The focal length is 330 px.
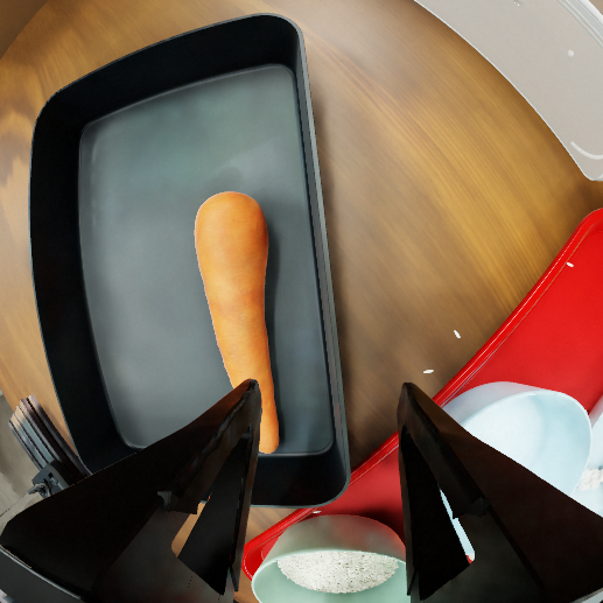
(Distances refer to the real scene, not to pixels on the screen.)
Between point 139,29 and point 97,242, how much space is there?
17.5 centimetres

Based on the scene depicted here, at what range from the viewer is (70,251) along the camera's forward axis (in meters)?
0.189

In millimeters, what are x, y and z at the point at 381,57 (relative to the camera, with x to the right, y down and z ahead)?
(48, -152, 160)

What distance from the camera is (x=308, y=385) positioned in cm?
19.0

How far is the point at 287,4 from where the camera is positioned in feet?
0.526

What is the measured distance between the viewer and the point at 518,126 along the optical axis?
15.5 centimetres

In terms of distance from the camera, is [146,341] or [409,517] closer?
[409,517]

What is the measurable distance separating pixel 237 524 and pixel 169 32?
0.290 metres

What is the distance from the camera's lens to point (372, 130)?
16.8 cm

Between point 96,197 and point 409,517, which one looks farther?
point 96,197

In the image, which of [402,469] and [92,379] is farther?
[92,379]

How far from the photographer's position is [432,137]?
164mm

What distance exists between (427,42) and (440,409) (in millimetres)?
217

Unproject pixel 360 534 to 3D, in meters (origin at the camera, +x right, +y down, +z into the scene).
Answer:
(0.035, 0.147, 0.167)

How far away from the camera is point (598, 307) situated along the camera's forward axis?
15.8 cm

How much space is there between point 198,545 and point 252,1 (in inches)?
11.55

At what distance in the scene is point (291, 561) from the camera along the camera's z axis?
195 millimetres
